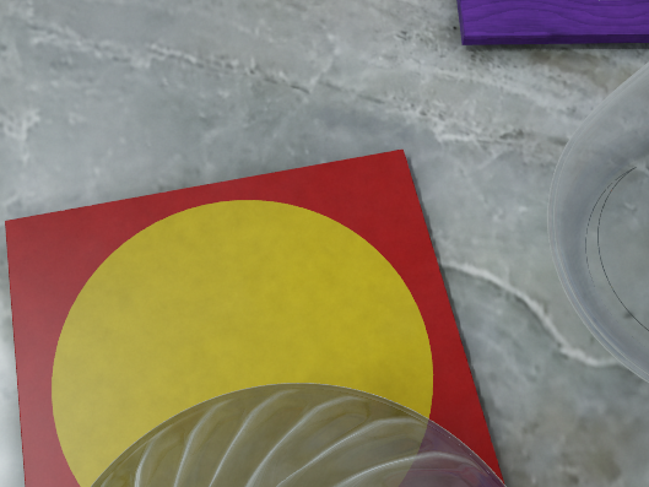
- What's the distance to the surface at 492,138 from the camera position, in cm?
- Looks like 25.6 centimetres.
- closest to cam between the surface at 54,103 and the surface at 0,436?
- I'd say the surface at 0,436.
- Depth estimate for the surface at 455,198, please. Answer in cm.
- Roughly 24.6 centimetres from the viewpoint.
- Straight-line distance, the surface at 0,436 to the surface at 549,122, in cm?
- Around 19.4 centimetres.
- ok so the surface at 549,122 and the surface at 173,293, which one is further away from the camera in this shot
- That's the surface at 549,122.
